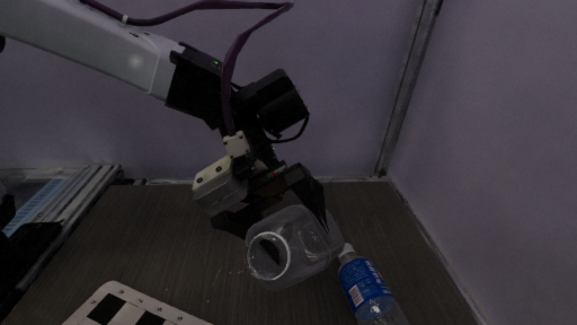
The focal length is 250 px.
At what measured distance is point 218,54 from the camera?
0.55 m

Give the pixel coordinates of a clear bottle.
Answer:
[313, 245]

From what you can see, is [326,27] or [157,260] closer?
[157,260]

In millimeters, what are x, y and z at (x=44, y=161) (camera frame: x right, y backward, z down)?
(-639, -662, -1)

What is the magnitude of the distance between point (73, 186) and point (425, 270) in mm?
782

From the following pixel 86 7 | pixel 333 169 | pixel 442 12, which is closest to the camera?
pixel 86 7

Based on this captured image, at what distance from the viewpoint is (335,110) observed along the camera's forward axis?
649 millimetres

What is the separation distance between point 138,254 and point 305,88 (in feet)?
1.61

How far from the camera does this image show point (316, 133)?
0.68 metres

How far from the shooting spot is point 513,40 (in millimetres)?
360

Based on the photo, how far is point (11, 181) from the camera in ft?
1.99

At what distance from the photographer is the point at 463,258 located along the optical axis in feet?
1.50

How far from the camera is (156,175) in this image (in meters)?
0.72

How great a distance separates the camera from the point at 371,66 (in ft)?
1.95

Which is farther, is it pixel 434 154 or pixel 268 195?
pixel 434 154

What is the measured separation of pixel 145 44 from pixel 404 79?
1.757 ft

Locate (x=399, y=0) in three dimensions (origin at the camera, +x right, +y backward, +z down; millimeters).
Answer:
(229, -522, -334)

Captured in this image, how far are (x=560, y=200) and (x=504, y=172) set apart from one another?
7.9cm
